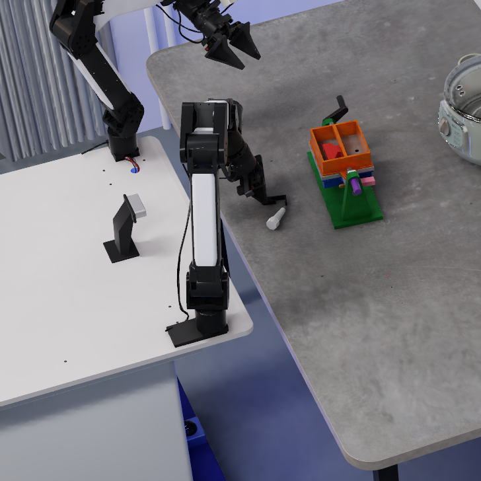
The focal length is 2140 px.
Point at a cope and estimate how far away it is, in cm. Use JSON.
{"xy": [347, 127], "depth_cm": 449.9}
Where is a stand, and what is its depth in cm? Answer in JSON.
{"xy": [342, 215], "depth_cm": 442.6}
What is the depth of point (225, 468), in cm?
497.6
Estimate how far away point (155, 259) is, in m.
4.38
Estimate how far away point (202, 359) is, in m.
5.25
